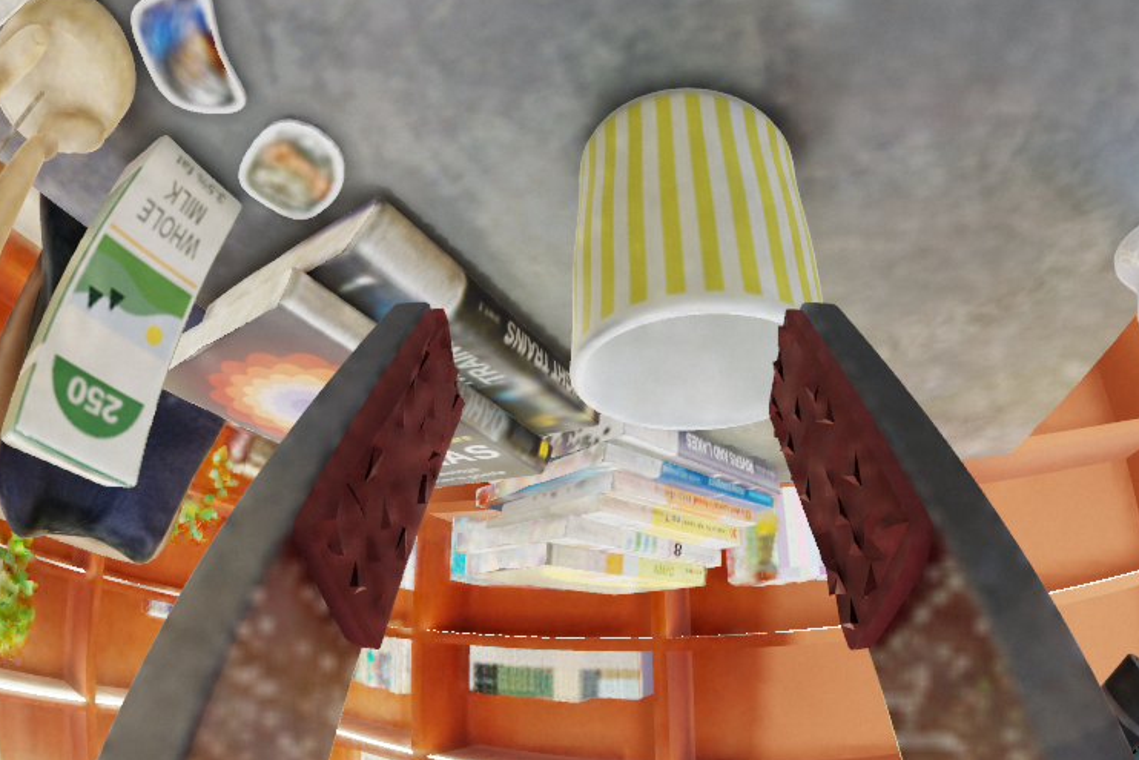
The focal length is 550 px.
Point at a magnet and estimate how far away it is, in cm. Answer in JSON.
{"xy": [184, 11], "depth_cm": 9.8}
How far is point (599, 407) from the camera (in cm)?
17.8
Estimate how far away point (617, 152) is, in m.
0.158
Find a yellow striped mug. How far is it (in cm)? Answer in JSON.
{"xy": [679, 258], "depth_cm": 13.2}
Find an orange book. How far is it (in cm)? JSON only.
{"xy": [713, 512], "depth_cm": 50.2}
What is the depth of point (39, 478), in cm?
37.2
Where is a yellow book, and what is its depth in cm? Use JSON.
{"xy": [677, 525], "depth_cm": 48.0}
